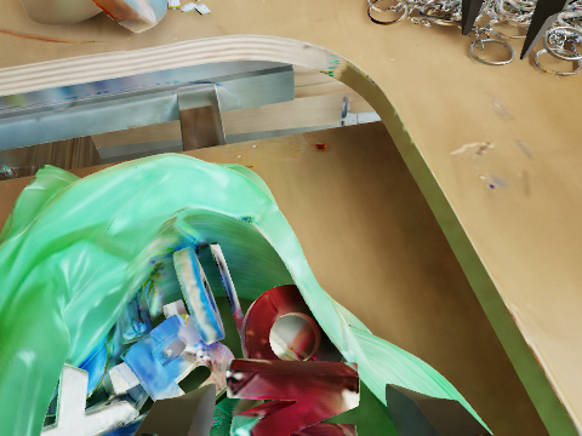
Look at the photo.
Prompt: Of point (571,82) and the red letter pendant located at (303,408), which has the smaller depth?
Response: The red letter pendant located at (303,408).

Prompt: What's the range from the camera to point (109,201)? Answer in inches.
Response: 6.6 inches.

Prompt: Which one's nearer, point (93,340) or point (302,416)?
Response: Point (302,416).

